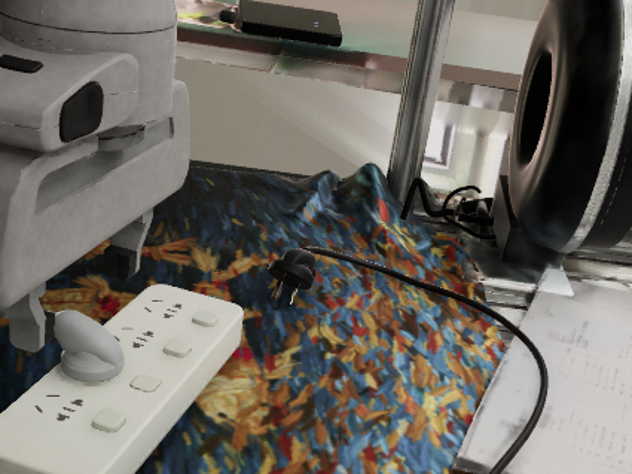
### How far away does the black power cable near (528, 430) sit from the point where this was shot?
21.8 in.

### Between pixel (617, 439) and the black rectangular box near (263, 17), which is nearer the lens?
Pixel (617, 439).

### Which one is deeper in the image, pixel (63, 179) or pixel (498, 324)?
Pixel (498, 324).

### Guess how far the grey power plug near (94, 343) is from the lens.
19.9 in.

